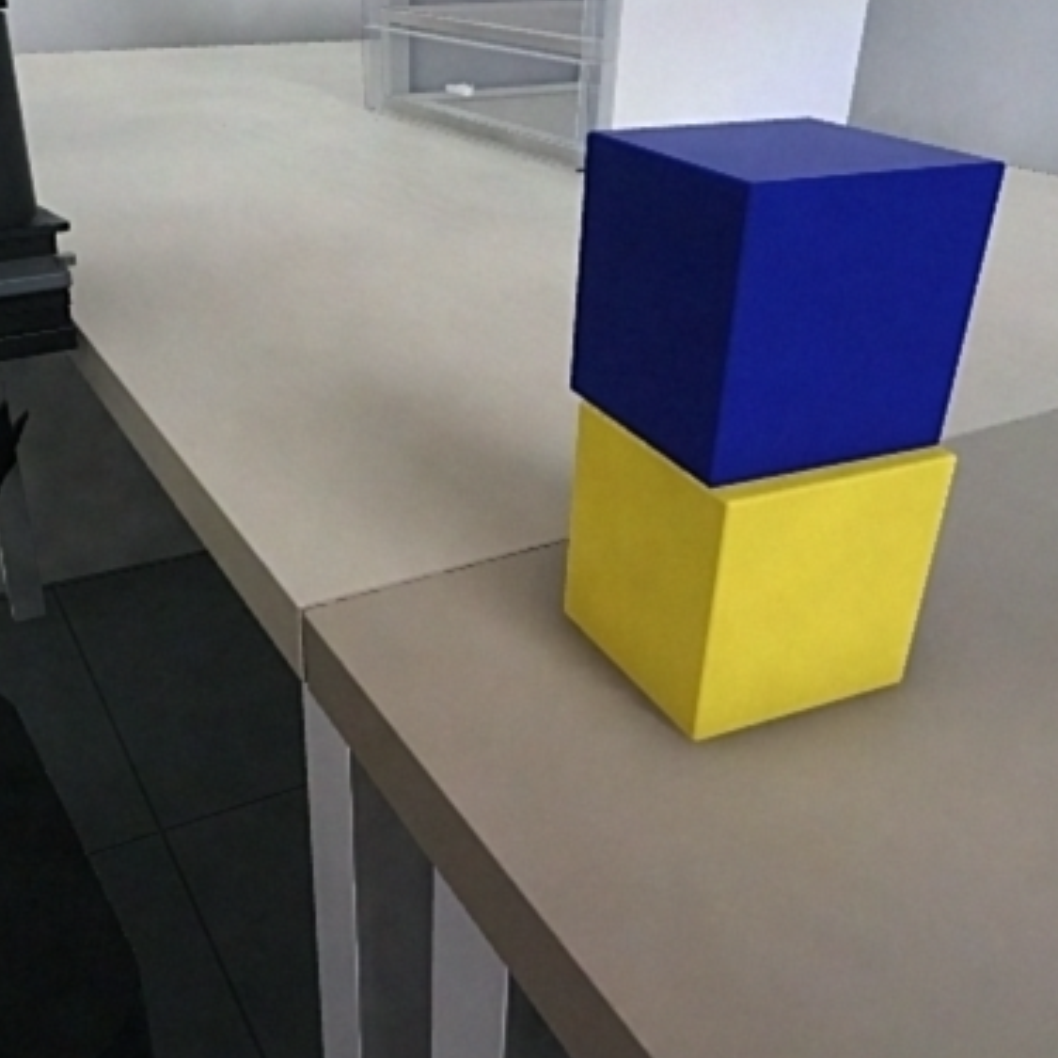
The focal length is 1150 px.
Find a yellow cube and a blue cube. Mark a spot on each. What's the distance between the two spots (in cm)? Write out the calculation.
Yellow cube: pixel (763, 591), depth: about 24.3 cm
Blue cube: pixel (822, 342), depth: about 22.5 cm
Difference across the image: about 4.9 cm
Depth difference = 24.3 - 22.5 = 1.8 cm
Distance = sqrt(difference across the image^2 + depth difference^2) = sqrt(4.9^2 + 1.8^2) = 5.2 cm
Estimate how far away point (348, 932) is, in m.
0.445
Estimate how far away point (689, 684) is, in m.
0.254
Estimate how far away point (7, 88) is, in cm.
48.0
